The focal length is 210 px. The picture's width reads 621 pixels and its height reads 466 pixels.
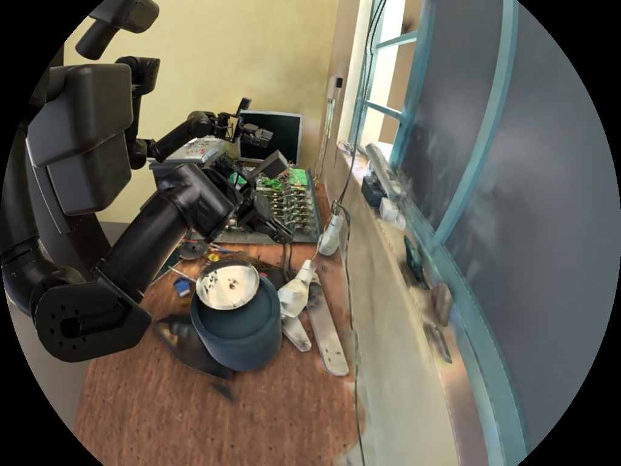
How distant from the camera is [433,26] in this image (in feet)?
0.73

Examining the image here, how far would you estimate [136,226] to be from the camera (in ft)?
0.69

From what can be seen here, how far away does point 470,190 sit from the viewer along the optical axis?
0.22m

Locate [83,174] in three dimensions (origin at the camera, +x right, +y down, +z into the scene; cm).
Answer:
(-43.2, -11.2, 23.3)

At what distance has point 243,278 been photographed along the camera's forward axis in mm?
386

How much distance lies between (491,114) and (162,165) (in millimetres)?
1371

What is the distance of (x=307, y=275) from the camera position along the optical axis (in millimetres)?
483

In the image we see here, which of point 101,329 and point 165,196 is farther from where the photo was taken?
point 165,196

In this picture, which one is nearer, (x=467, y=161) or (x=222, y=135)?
(x=467, y=161)

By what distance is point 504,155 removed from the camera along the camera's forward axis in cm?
16.4

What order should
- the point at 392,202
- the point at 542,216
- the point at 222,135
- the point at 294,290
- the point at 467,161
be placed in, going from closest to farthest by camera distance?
the point at 542,216
the point at 467,161
the point at 392,202
the point at 294,290
the point at 222,135

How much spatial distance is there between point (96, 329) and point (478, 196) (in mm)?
464

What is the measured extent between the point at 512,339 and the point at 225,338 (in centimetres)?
39.5

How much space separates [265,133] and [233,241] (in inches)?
17.15

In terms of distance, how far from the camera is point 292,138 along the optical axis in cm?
119.3

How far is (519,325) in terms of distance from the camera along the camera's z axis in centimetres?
13.1

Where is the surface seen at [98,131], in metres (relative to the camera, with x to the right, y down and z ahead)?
(-0.378, -0.180, 0.216)
